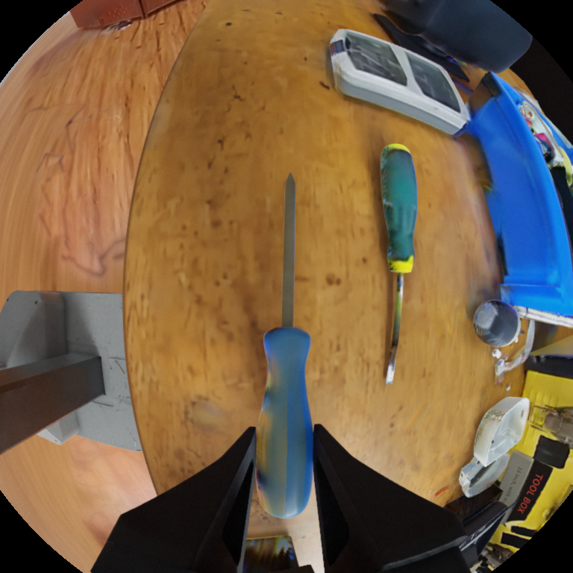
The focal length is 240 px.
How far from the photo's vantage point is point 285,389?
9.2 centimetres

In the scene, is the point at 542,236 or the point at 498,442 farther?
the point at 498,442

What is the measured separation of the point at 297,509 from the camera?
0.260ft

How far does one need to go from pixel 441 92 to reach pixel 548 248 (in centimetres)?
16.9

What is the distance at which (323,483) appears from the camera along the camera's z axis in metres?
0.07

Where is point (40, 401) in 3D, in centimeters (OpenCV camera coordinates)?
(-50.9, 23.9, 27.1)

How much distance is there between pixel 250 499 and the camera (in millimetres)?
71

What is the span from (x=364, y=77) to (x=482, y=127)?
131 millimetres

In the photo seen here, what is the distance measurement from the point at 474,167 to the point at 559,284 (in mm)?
145

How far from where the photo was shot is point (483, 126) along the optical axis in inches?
5.61

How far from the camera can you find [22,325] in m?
0.36

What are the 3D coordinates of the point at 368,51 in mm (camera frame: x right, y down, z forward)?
(74, -212, 135)

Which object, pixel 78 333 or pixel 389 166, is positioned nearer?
pixel 389 166

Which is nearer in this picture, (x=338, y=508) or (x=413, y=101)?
(x=338, y=508)

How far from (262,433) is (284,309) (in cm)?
5.6

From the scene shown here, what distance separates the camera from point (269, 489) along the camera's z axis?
3.22 inches

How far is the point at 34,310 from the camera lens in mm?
402
